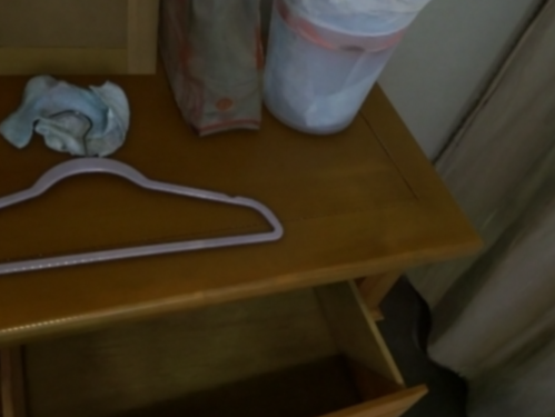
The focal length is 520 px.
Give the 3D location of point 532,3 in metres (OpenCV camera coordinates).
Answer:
(0.557, -0.446, 1.140)

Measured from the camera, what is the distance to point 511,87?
125.1 centimetres

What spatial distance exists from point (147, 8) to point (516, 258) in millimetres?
960

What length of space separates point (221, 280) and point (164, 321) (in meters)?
0.267

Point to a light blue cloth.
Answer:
(100,105)

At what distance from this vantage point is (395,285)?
1.770 meters

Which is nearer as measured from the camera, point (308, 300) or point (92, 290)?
point (92, 290)

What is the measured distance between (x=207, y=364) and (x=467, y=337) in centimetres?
91.2

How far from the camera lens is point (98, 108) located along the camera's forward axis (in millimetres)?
715

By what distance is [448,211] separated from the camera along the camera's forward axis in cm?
77.5

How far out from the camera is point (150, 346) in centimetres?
79.7

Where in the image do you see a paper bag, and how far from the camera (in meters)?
(197, 63), 0.678 meters

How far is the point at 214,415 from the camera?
2.456 feet

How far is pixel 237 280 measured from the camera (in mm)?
611

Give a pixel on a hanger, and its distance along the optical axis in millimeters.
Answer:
[88,164], 650 millimeters

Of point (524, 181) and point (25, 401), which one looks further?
point (524, 181)

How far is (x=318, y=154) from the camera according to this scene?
78.7 centimetres

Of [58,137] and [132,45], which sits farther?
[132,45]

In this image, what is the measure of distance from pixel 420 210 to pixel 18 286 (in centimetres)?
53.0

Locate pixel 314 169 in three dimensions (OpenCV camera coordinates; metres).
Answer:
(0.054, -0.056, 0.763)
